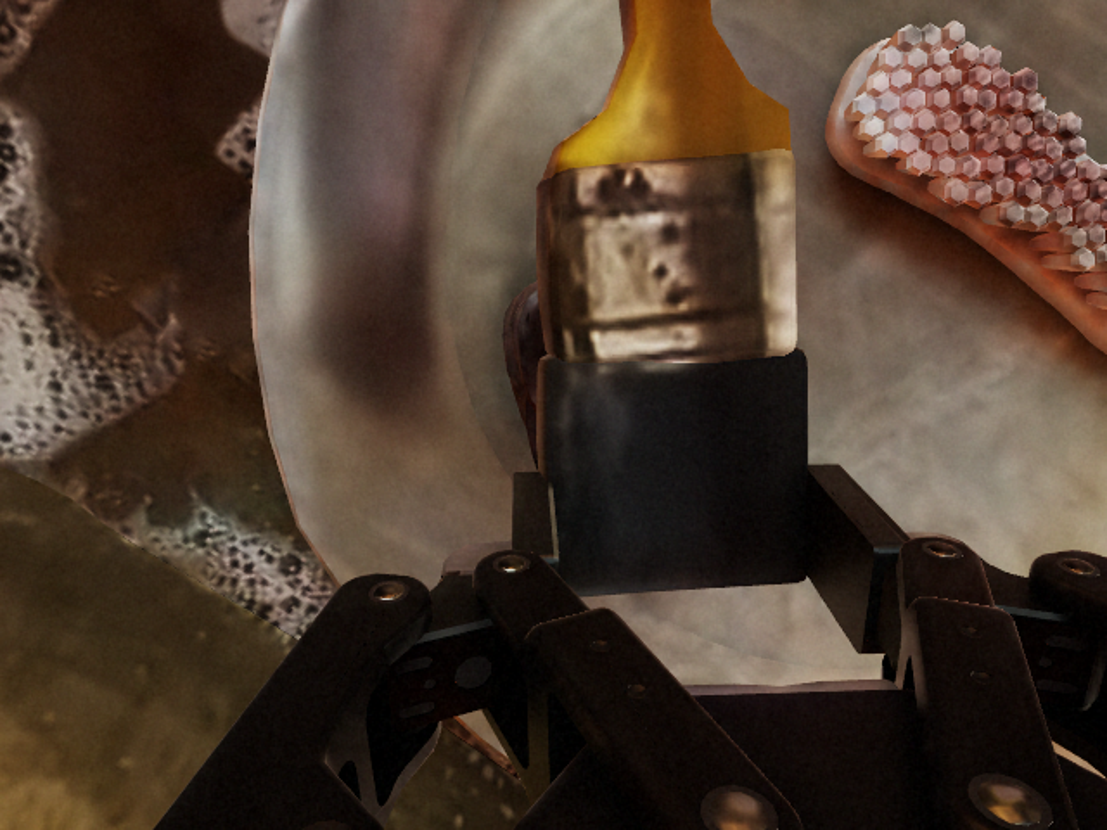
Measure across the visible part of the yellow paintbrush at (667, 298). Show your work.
True size ≈ 5.1 cm
Edge pixels: (538, 298), (795, 298)
Size in the image = 795 - 538 = 257 px
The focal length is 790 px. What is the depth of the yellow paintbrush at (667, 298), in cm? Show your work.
Depth = focal length · true size / size in the image = 790 · 5.1 / 257 = 15.7 cm
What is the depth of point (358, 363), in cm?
23.8
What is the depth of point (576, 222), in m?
0.15
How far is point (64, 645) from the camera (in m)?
0.27
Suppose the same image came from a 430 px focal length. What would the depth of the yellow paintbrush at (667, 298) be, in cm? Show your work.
Depth = focal length · true size / size in the image = 430 · 5.1 / 257 = 8.5 cm
